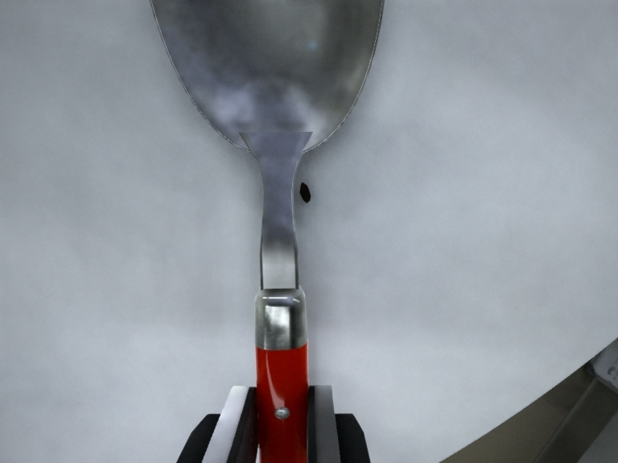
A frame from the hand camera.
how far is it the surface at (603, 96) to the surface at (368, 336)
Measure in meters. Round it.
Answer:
My estimate is 0.12 meters.
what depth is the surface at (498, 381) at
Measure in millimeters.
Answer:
It's 116 millimeters away.
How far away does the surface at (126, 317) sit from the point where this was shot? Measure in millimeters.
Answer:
Around 105 millimeters.
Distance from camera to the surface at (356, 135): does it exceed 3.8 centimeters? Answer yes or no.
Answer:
Yes
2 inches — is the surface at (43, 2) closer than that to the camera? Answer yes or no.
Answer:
No
